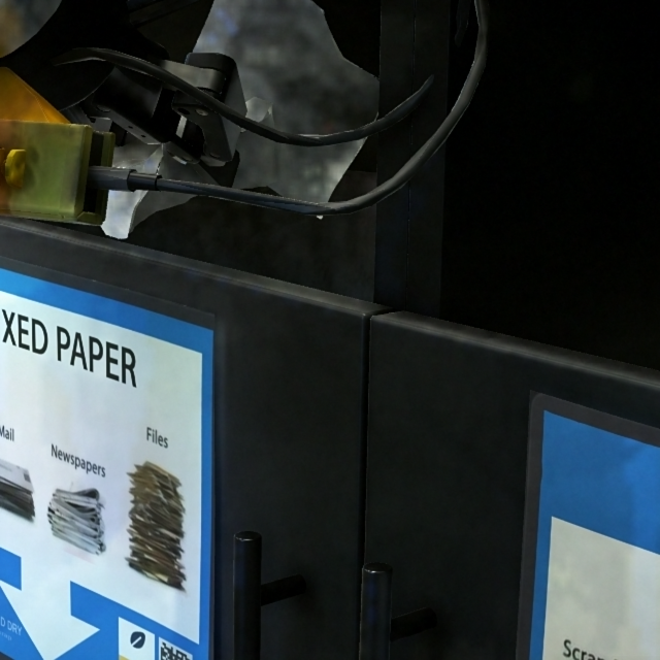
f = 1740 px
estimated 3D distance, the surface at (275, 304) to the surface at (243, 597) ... 12.7 cm
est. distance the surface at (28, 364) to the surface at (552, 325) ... 29.6 cm
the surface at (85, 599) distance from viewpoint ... 89.9 cm
